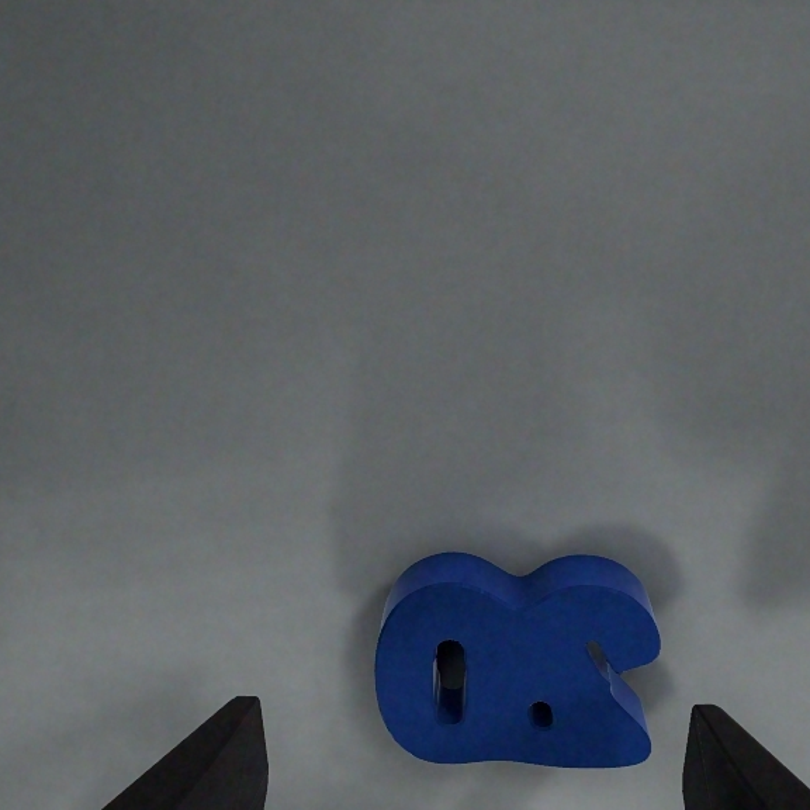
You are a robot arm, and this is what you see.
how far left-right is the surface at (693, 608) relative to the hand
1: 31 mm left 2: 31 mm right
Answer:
2
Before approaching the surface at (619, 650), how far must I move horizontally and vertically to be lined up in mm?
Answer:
19 mm right, 5 mm up
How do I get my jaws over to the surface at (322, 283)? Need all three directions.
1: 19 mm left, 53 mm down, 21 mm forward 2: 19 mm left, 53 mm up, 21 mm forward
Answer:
2
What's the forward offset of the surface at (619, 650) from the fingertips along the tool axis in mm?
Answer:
12 mm
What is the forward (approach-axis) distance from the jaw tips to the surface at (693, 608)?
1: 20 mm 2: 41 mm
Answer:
1
